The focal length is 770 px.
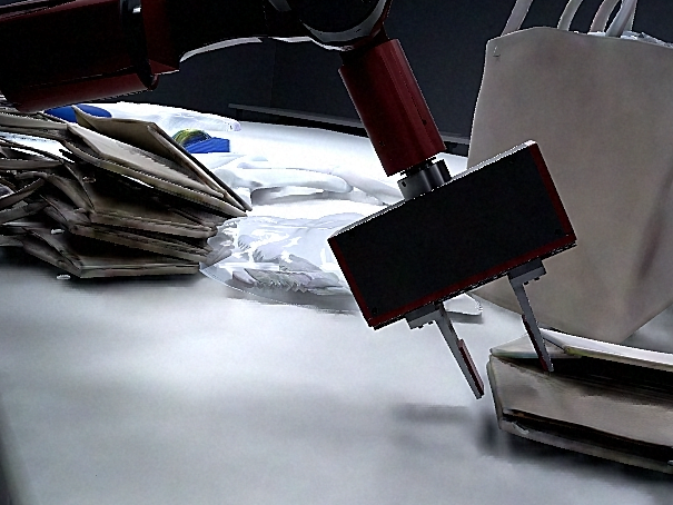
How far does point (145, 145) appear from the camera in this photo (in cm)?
92.9

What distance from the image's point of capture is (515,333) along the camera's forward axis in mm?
822

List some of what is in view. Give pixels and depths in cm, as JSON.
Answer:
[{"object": "folded tote", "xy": [136, 203], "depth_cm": 83.0}]

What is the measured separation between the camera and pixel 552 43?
818 millimetres

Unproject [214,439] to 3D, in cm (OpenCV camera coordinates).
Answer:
(-7.9, 12.1, 48.4)

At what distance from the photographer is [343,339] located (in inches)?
28.54

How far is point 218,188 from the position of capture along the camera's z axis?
83.9 cm

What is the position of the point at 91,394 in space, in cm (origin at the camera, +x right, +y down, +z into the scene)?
(-17.3, 10.1, 53.0)

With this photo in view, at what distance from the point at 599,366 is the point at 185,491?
39.8 centimetres

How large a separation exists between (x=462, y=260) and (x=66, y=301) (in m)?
0.40

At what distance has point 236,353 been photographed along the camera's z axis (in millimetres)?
651

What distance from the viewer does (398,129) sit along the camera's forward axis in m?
0.54

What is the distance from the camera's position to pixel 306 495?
429 millimetres
